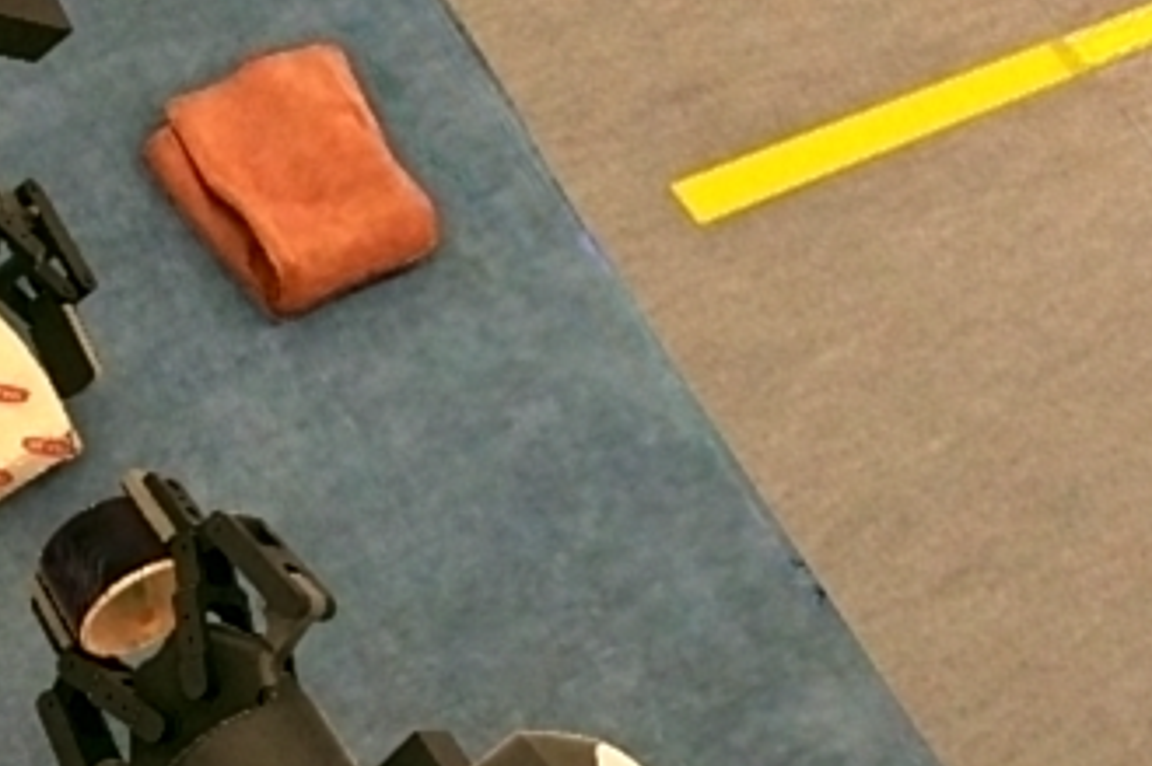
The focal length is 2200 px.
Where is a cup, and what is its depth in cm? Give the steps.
Pixel: (103, 540)
Opposite edges: (59, 604), (170, 549)
Span in the image = √((170 - 59)² + (604 - 549)²) = 124 px
Actual span ≈ 5.0 cm
Distance = focal length × actual span / span in the image = 2200 × 5.0 / 124 = 88.7 cm
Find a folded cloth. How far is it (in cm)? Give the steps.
Pixel: (281, 162)
Opposite edges: (203, 231), (378, 129)
Span in the image = √((378 - 203)² + (231 - 129)²) = 203 px
Actual span ≈ 12.0 cm
Distance = focal length × actual span / span in the image = 2200 × 12.0 / 203 = 130.0 cm
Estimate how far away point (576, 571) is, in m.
1.166
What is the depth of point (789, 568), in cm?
119.7
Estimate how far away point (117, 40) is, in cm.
125.9
